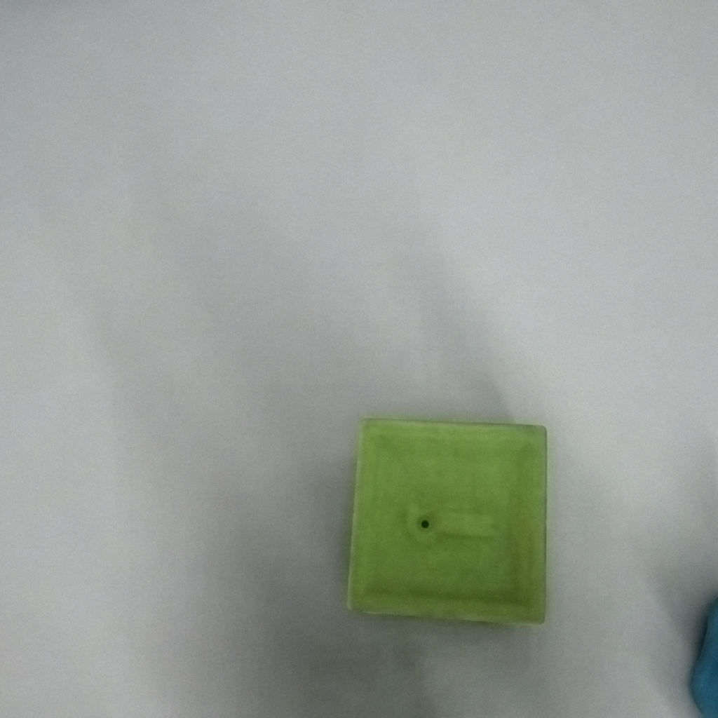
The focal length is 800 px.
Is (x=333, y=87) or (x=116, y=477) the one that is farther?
(x=333, y=87)

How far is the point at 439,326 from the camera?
0.967 feet

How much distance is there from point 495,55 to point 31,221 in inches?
7.78

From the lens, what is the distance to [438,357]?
11.49 inches

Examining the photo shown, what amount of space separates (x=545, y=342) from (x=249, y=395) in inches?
4.30

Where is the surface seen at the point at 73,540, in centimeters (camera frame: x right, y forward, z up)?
(-10.3, 29.0, -6.5)

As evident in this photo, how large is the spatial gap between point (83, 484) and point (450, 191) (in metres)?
0.175

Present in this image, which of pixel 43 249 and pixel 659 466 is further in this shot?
pixel 43 249

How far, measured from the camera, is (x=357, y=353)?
0.296m

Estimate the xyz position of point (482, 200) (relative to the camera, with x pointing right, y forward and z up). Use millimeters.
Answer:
(47, 306, 60)

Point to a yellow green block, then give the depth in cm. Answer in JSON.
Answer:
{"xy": [488, 499], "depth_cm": 22.5}

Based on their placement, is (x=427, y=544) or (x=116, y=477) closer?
(x=427, y=544)

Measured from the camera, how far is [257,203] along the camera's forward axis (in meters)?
0.316

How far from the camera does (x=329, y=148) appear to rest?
31.9 cm

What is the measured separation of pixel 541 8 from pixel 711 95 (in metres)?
0.075

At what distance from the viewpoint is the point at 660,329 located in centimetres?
28.5

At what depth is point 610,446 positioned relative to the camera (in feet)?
0.908

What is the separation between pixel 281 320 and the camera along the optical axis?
302 millimetres
